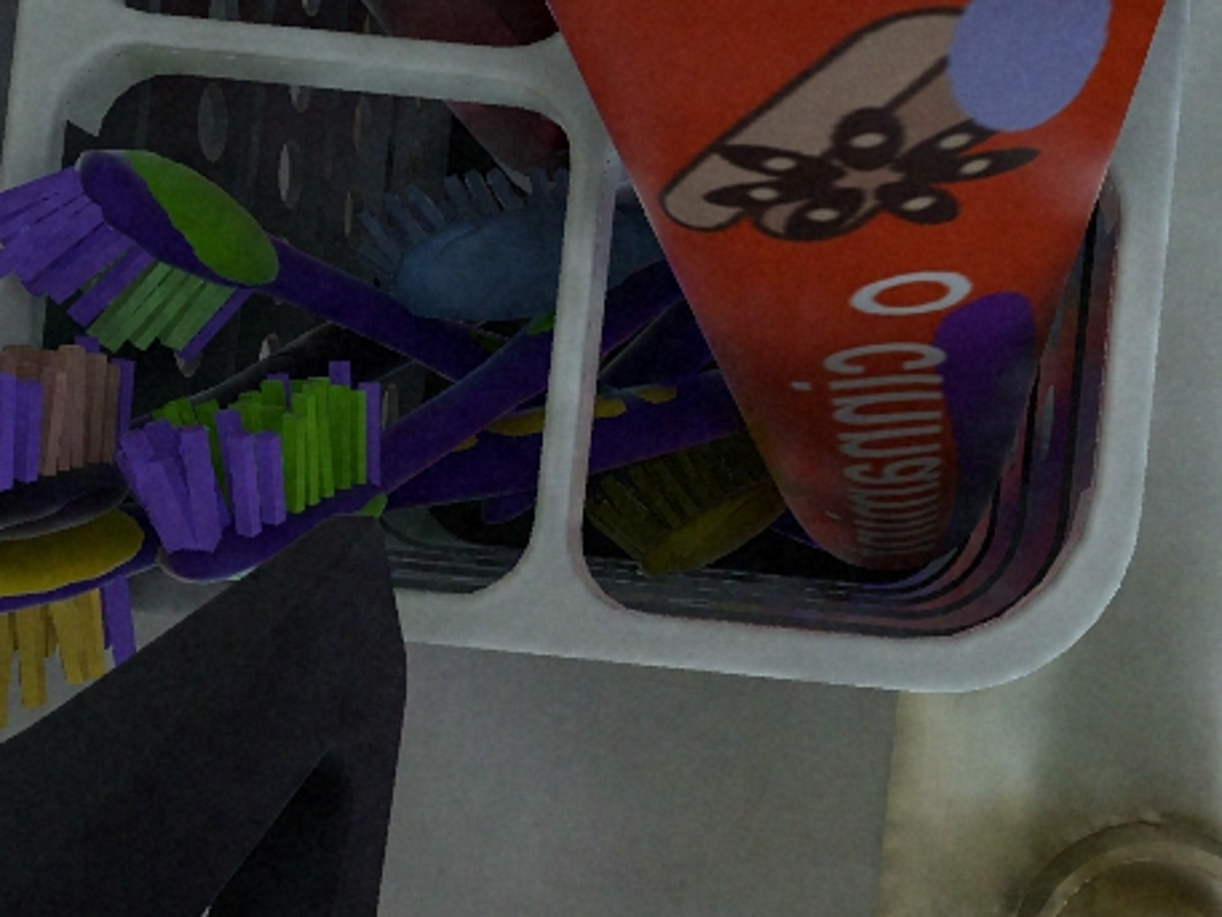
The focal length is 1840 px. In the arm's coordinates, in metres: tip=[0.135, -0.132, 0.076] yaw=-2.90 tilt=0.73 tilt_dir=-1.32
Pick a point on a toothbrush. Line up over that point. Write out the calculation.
Toothbrush: at (143, 239)
Going straight down, the gripper lands at: (844, 603)
Error right in the picture ≈ -0.068 m
Error up in the picture ≈ 0.033 m
Picture right, in the arm's axes = (cos(yaw), sin(yaw)) = (cos(-2.90), sin(-2.90)) = (-0.971, -0.239)
Picture up, in the arm's axes = (-sin(yaw), cos(yaw)) = (0.239, -0.971)
Move = error right × picture right + error up × picture up = -0.068 × (-0.971, -0.239) + 0.033 × (0.239, -0.971) = (0.074, -0.016) m
Goal = tip + move = (0.135, -0.132) + (0.074, -0.016) = (0.209, -0.148) m
Distance to move = √(0.074² + (-0.016)²) = 0.076 m
Already lined up (within 0.02 m)? 0.076 ≥ 0.02, so no
